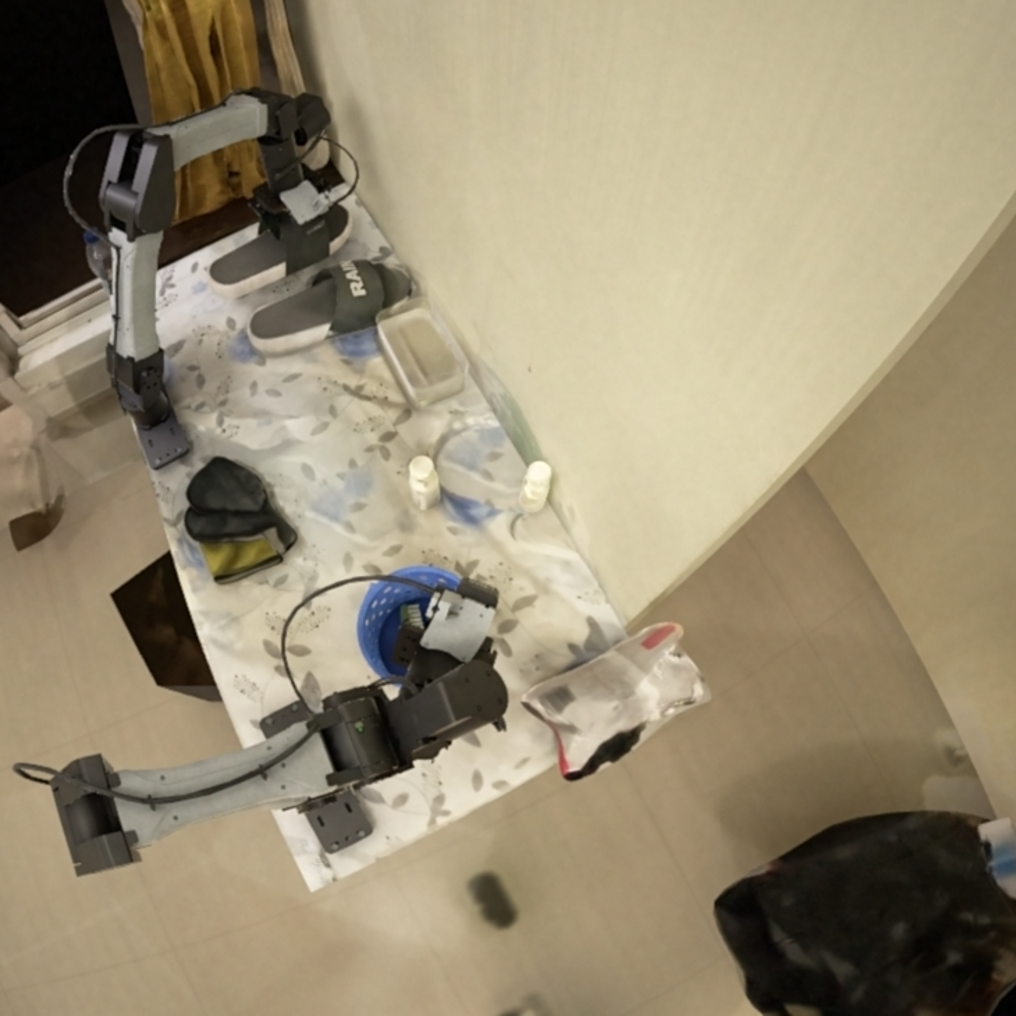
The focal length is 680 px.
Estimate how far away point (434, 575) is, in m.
0.823
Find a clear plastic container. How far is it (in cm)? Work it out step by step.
Location: (429, 350)
Edge pixels: (393, 366), (453, 336)
Size in pixels = √((453 − 393)² + (366 − 336)²) = 67 px
True size ≈ 10.3 cm
Depth = focal length × true size / size in pixels = 680 × 10.3 / 67 = 104.5 cm
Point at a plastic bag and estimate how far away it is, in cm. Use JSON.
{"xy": [596, 702], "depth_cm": 76.9}
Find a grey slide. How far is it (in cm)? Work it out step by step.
Location: (274, 327)
Edge pixels: (248, 325), (411, 278)
Size in pixels = √((411 − 248)² + (325 − 278)²) = 170 px
True size ≈ 28.3 cm
Depth = focal length × true size / size in pixels = 680 × 28.3 / 170 = 113.2 cm
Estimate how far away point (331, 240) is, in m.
1.109
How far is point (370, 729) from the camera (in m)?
0.546
